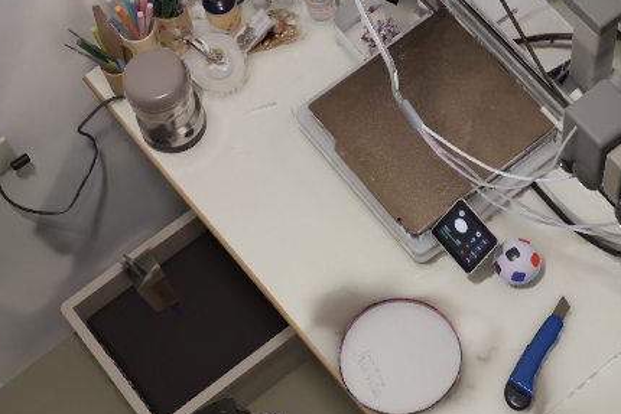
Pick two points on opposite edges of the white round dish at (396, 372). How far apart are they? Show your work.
Actual size: about 17.3 cm
Opposite edges: (339, 357), (461, 357)
Apparent size = 461 - 339 = 122 px
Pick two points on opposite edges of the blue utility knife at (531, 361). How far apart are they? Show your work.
Actual size: about 15.8 cm
Opposite edges: (511, 409), (553, 310)
Apparent size = sqrt((553 - 511)^2 + (409 - 310)^2) = 108 px
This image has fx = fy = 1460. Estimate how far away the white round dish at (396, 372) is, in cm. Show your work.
Distance = focal length * actual size / apparent size = 1460 * 17.3 / 122 = 207.0 cm
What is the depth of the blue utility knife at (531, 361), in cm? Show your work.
Distance = focal length * actual size / apparent size = 1460 * 15.8 / 108 = 213.6 cm
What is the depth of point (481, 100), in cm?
211.5
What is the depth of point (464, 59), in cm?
214.3
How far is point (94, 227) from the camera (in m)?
2.684
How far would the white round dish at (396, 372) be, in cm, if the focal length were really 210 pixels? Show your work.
Distance = focal length * actual size / apparent size = 210 * 17.3 / 122 = 29.8 cm
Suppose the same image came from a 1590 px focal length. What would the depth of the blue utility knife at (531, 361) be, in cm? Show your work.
Distance = focal length * actual size / apparent size = 1590 * 15.8 / 108 = 232.6 cm
